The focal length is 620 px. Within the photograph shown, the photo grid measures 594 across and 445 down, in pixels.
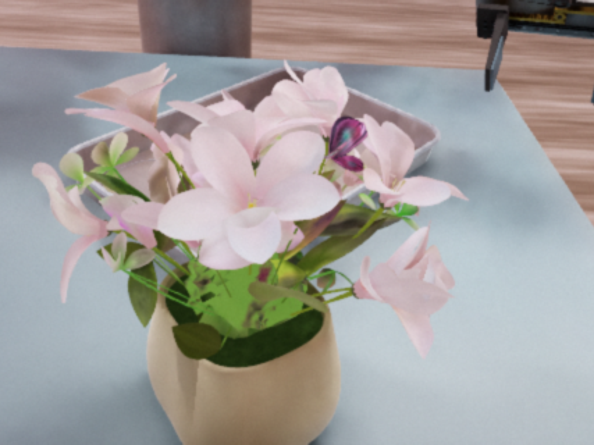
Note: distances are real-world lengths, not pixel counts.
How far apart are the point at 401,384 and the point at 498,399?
6.4 centimetres

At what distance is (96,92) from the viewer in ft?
0.965

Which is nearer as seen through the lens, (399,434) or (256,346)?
(256,346)

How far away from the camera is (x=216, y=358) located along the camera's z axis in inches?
12.73

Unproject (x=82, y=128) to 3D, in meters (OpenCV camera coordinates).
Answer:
(-0.221, -0.097, 0.651)

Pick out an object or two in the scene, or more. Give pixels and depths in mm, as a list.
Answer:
- potted pink flowers (220,316): 334 mm

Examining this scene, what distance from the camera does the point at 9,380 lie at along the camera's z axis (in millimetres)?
399

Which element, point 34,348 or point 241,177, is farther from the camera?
point 34,348

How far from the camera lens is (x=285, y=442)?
13.56 inches

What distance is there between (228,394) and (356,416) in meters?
0.110

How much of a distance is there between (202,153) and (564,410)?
0.984 feet

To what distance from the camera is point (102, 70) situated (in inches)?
30.05

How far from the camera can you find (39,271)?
1.569ft

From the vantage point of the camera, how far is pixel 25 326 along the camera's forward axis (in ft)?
1.427

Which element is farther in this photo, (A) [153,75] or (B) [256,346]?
(B) [256,346]

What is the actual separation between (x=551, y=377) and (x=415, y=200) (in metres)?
0.215

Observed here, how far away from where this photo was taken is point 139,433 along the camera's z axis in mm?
374

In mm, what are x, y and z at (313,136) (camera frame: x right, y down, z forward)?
(8, -38, 280)
